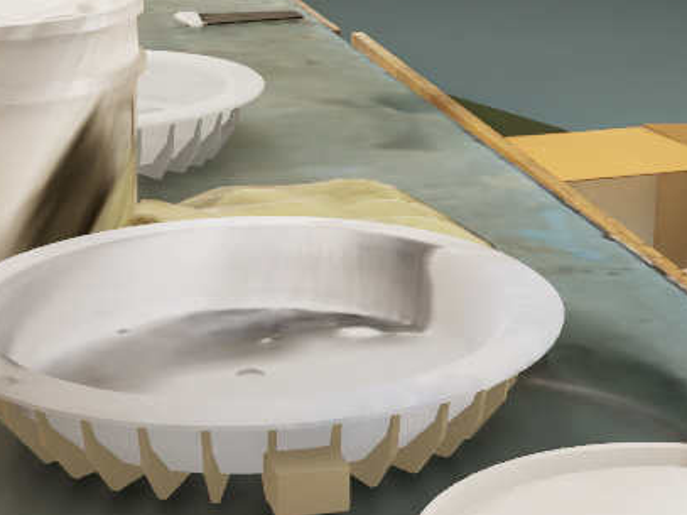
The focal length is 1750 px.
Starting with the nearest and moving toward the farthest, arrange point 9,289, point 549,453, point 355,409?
1. point 355,409
2. point 549,453
3. point 9,289

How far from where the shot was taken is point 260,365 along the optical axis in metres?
0.485

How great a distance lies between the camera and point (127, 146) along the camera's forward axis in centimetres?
55.5

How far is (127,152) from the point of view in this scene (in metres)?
0.556

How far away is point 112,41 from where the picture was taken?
536 millimetres

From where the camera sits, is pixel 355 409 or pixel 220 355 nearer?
pixel 355 409

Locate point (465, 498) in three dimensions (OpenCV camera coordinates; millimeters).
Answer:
(28, 56, 406)

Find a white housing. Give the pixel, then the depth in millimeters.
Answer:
(260, 389), 468 millimeters

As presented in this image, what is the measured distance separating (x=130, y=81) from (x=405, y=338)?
0.126m

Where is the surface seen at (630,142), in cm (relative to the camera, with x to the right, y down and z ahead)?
(27.0, -10.8, 164.9)

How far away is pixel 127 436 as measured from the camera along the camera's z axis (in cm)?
41.2

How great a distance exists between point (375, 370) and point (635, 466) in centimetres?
8.7

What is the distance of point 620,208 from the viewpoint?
1745mm

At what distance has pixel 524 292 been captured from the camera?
477mm

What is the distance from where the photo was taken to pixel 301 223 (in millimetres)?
544

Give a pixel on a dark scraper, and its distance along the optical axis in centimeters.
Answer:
[235, 17], 109.3 centimeters

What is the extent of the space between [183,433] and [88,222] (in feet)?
0.496

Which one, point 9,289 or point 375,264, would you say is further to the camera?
point 375,264

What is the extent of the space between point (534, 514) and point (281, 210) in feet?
0.744
